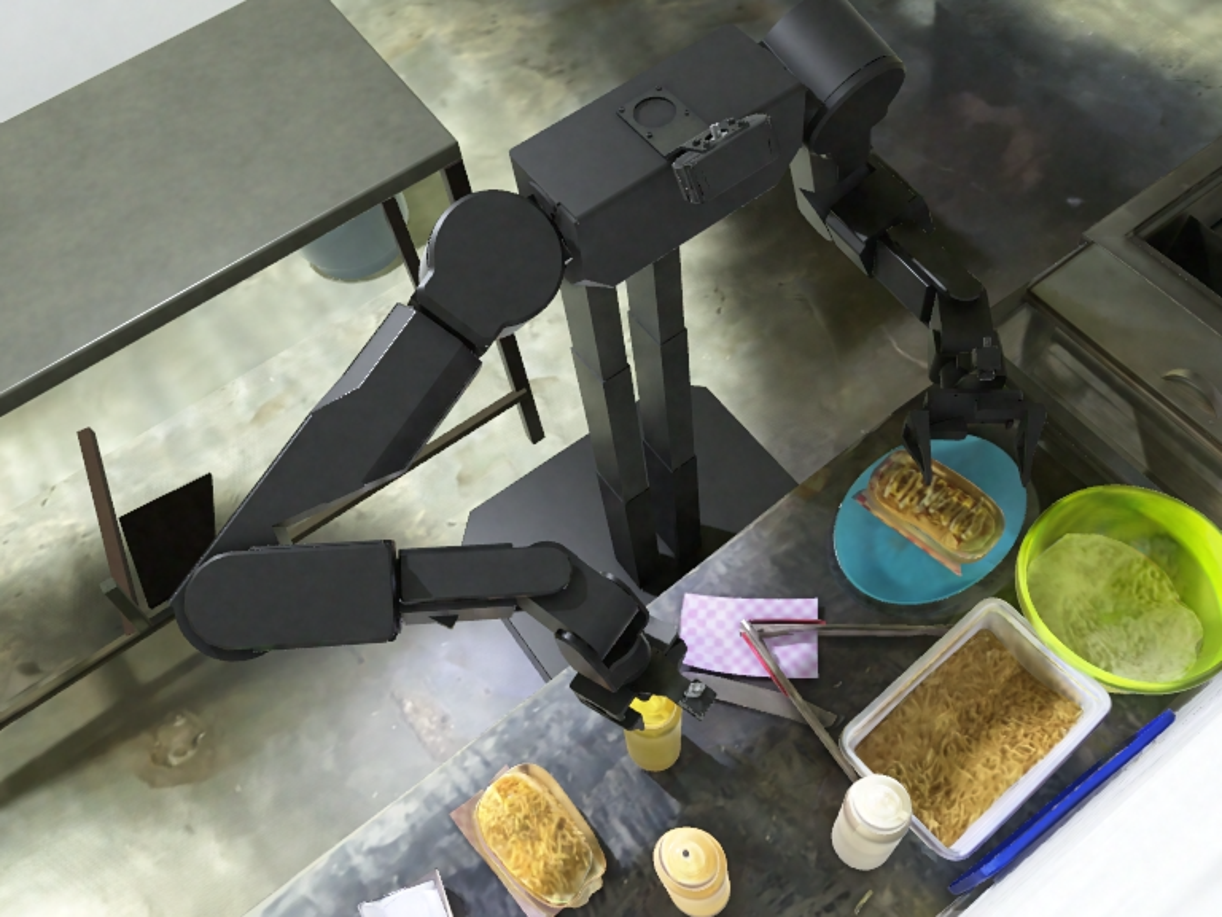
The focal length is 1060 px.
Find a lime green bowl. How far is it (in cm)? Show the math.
Position in the image: (1171, 519)
Edges: (1118, 485), (1118, 692)
Span in the image = 692 - 485 = 207 px
True span ≈ 24.8 cm
Depth = focal length * true span / span in the image = 1060 * 24.8 / 207 = 127.0 cm
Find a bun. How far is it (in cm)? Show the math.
Position in the image: (535, 844)
Edges: (489, 781), (585, 904)
Span in the image = sqrt((585 - 489)^2 + (904 - 781)^2) = 156 px
True span ≈ 17.1 cm
Depth = focal length * true span / span in the image = 1060 * 17.1 / 156 = 116.2 cm
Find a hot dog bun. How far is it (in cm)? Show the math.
Position in the image: (902, 497)
Edges: (876, 465), (991, 549)
Span in the image = sqrt((991 - 876)^2 + (549 - 465)^2) = 142 px
True span ≈ 17.2 cm
Depth = focal length * true span / span in the image = 1060 * 17.2 / 142 = 128.4 cm
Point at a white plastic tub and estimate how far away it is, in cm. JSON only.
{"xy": [1025, 653], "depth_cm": 121.9}
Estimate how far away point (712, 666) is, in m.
1.294
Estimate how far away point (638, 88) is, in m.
0.994
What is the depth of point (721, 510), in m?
2.056
